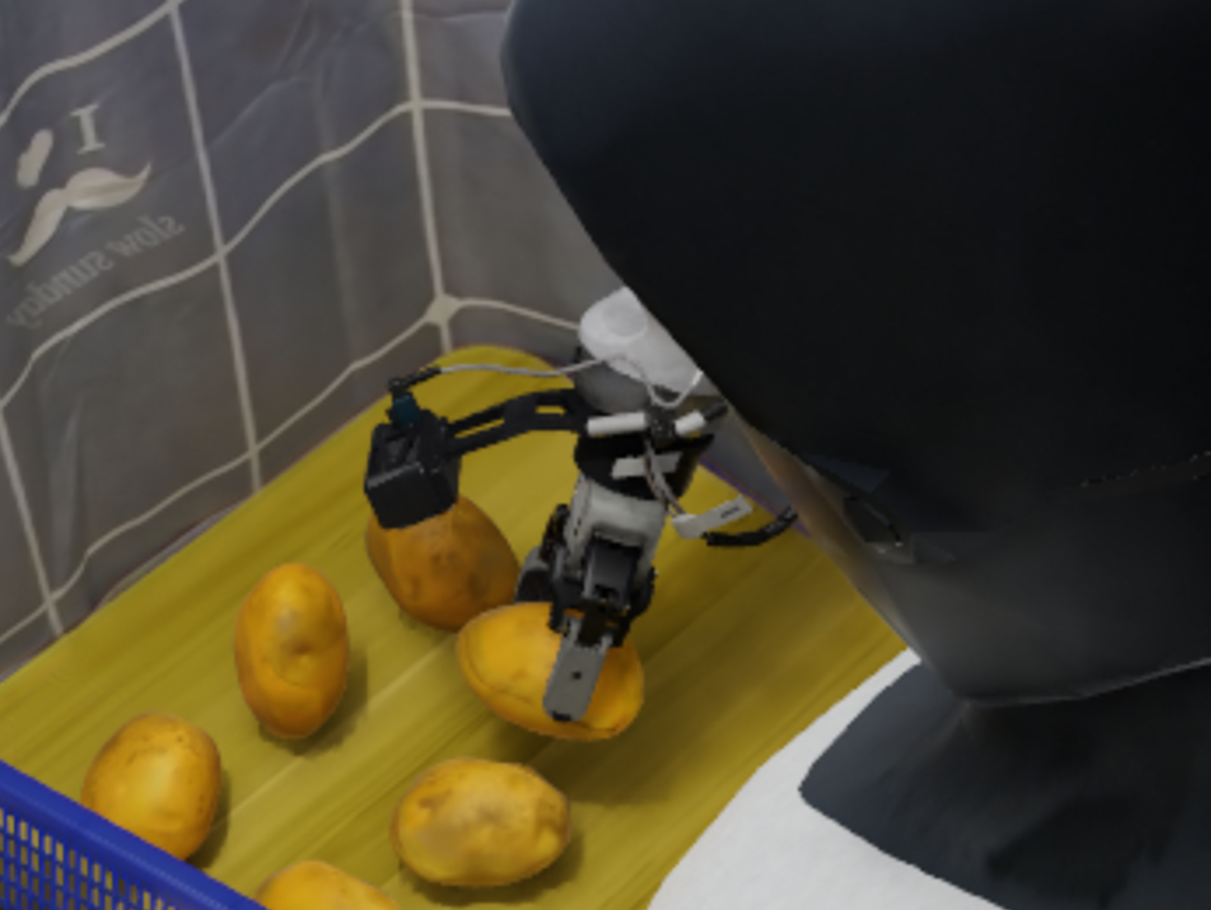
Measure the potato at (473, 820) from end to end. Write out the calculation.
Actual size ~ 8.8 cm
Edges: (392, 820), (570, 820)
Apparent size = 570 - 392 = 178 px
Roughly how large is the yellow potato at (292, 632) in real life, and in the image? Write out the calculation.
Actual size ~ 9.2 cm
Edges: (292, 563), (292, 737)
Apparent size = 737 - 563 = 174 px
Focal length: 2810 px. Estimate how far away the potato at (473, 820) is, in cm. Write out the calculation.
Depth = focal length * actual size / apparent size = 2810 * 8.8 / 178 = 138.9 cm
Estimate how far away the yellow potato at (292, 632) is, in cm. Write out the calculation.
Depth = focal length * actual size / apparent size = 2810 * 9.2 / 174 = 148.6 cm
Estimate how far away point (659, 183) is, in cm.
57.4
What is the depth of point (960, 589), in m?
0.595
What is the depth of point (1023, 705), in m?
0.642
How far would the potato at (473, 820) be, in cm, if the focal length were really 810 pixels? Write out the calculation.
Depth = focal length * actual size / apparent size = 810 * 8.8 / 178 = 40.0 cm
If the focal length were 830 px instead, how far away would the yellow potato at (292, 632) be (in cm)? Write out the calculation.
Depth = focal length * actual size / apparent size = 830 * 9.2 / 174 = 43.9 cm
